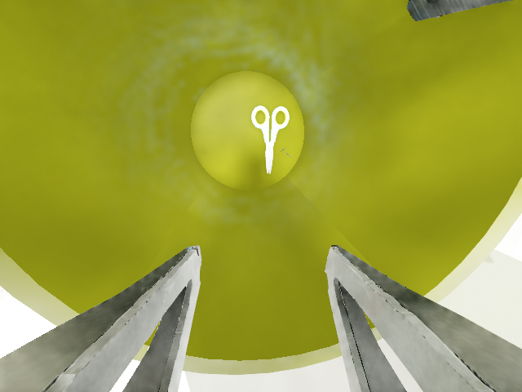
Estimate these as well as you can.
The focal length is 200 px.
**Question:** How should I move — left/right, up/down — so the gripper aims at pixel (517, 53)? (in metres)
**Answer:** 0.130 metres to the right / 0.084 metres up

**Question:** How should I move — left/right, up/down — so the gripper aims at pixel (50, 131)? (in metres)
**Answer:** 0.123 metres to the left / 0.047 metres up

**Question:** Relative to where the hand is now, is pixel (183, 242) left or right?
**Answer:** Left

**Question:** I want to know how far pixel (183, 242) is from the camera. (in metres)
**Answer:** About 0.201 metres

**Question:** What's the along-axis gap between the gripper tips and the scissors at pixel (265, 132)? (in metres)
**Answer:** About 0.301 metres

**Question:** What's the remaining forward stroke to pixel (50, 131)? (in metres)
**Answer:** About 0.052 metres

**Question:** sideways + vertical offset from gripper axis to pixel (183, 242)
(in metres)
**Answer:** 0.080 metres to the left / 0.071 metres down

